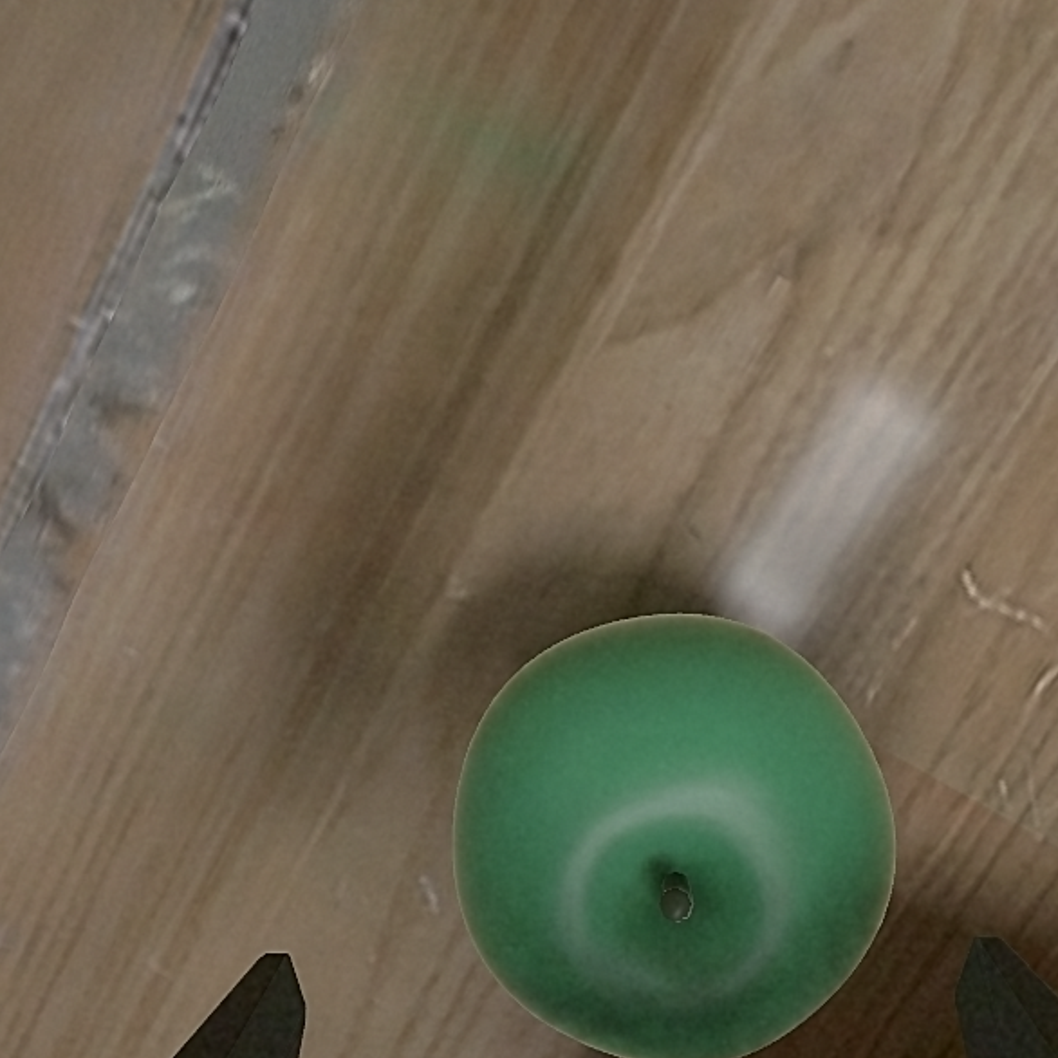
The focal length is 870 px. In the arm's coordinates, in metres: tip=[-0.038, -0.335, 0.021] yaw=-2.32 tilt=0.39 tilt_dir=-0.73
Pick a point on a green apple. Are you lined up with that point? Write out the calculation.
Green apple: at (705, 800)
Spot straight below the gripper: (629, 951)
Gap right in the picture ≈ 0.010 m
Gap up in the picture ≈ 0.023 m
Picture right, in the arm's axes = (cos(yaw), sin(yaw)) = (cos(-2.32), sin(-2.32)) = (-0.681, -0.732)
Picture up, in the arm's axes = (-sin(yaw), cos(yaw)) = (0.732, -0.681)
Move = gap right * picture right + gap up * picture up = 0.010 * (-0.681, -0.732) + 0.023 * (0.732, -0.681) = (0.010, -0.023) m
Target = tip + move = (-0.038, -0.335) + (0.010, -0.023) = (-0.028, -0.358) m
Length of the move = sqrt(0.010^2 + (-0.023)^2) = 0.025 m
Lined up (within 0.02 m)? 0.025 >= 0.02, so no
